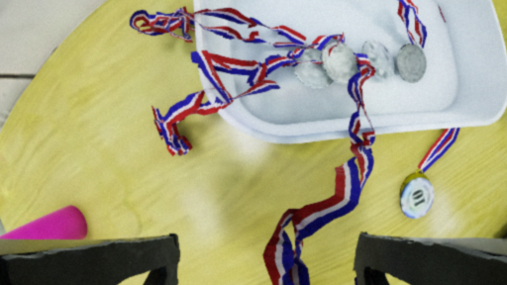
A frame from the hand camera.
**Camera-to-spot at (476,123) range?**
13.0 centimeters.

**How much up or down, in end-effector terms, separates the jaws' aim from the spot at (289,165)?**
0.7 centimeters up.

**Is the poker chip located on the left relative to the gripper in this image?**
No.

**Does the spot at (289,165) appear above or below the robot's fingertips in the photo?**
Above.

